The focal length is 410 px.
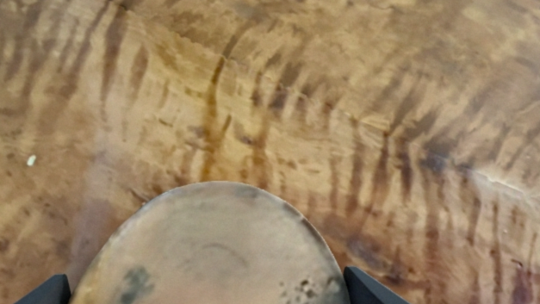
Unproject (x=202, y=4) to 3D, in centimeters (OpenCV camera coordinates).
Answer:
(-4.2, -8.9, 24.9)

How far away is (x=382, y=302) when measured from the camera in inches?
3.55

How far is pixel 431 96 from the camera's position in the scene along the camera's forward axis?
25.5 cm

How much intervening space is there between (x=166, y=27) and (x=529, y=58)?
21.5 cm

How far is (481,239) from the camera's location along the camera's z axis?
23.8cm

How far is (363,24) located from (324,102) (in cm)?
5.6

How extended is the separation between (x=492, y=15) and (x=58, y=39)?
260 millimetres

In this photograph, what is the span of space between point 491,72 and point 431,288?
13.1 centimetres

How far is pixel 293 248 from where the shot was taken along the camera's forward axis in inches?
4.29

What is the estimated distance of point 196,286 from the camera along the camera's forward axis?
0.338 ft

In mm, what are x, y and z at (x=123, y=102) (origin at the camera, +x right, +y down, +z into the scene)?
(-84, -28, 227)

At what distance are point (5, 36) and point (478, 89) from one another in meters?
0.28

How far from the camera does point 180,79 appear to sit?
23.5cm

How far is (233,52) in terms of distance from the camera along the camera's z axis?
9.61 inches

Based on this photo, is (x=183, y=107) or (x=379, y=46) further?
(x=379, y=46)

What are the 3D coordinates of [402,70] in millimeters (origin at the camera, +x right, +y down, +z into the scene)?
(75, -47, 257)

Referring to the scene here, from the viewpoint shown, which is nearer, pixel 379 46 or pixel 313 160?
pixel 313 160

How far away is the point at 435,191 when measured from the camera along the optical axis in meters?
0.24

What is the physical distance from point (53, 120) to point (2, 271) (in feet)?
0.28

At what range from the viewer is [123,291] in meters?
0.10
